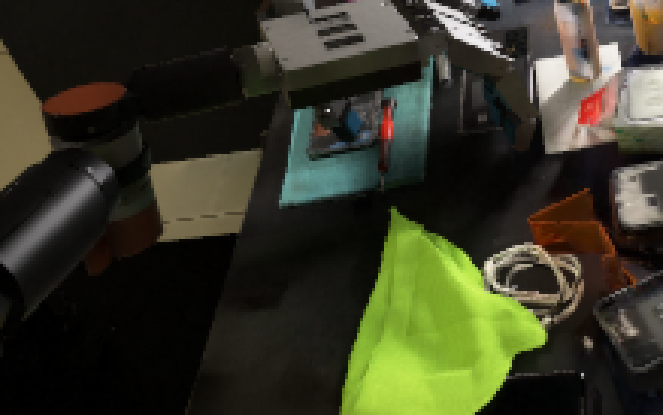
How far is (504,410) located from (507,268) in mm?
150

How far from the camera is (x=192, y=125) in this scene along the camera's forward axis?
2449 mm

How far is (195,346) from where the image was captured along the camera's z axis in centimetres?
159.0

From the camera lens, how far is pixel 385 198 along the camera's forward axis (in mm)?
1109

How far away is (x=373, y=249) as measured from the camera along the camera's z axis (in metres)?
1.07

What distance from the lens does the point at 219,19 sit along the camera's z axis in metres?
2.24

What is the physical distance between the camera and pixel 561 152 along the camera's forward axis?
3.517 feet

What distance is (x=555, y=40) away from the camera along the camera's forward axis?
3.901 feet

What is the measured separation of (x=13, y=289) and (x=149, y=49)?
1.53 meters

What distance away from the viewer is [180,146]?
98.38 inches

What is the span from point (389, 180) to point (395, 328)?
17.9cm

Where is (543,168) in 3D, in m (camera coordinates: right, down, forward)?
(0.190, -0.035, 1.066)

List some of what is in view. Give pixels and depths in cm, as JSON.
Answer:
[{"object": "green cloth", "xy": [425, 389], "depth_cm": 92.3}]

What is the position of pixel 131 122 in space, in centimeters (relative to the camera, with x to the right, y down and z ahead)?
(-16.1, -7.0, 99.8)
